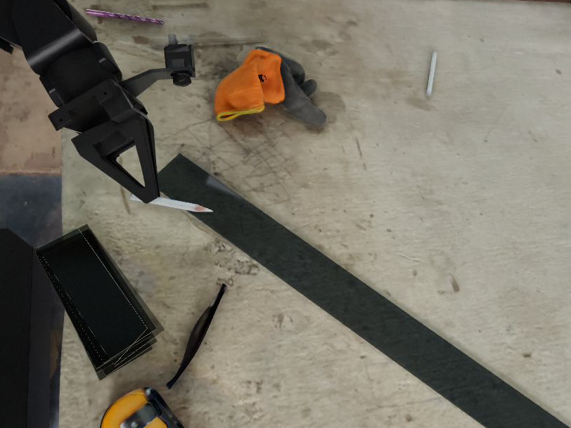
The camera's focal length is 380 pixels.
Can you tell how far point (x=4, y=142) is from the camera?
131.4 cm
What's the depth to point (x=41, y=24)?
31.7 cm
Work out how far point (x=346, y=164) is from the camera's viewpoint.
63.1 cm
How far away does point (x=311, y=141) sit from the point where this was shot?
63.4 cm
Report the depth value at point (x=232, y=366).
42.8 cm
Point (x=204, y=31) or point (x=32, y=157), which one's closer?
Point (x=204, y=31)
